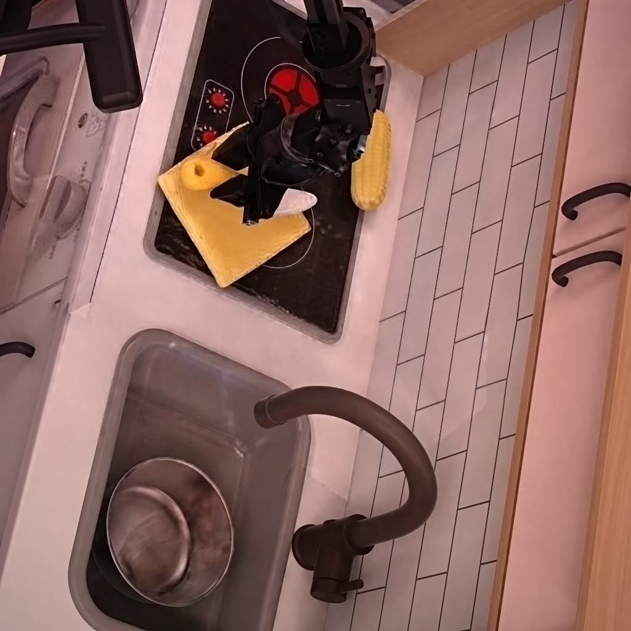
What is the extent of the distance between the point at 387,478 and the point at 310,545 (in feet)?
0.27

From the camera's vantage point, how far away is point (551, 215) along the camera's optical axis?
1.51 m

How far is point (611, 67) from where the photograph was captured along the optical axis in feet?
4.98

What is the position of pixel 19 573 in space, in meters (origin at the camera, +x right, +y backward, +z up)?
(-0.213, -1.507, -0.185)

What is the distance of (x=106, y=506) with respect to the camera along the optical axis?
158.9 cm

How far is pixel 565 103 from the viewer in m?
1.55

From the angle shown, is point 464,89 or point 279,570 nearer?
point 279,570

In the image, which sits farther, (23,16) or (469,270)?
(469,270)

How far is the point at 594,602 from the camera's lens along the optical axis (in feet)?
4.07

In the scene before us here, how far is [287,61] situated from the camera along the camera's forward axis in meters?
1.77

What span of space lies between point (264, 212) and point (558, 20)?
315 millimetres

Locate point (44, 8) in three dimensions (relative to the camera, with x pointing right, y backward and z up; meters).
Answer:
(-0.250, -1.934, 0.283)

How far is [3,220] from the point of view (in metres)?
1.79

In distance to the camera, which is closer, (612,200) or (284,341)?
(612,200)

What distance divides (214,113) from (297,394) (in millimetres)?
292

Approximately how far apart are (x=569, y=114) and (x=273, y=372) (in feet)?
1.08

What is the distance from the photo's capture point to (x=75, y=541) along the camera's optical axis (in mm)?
1539
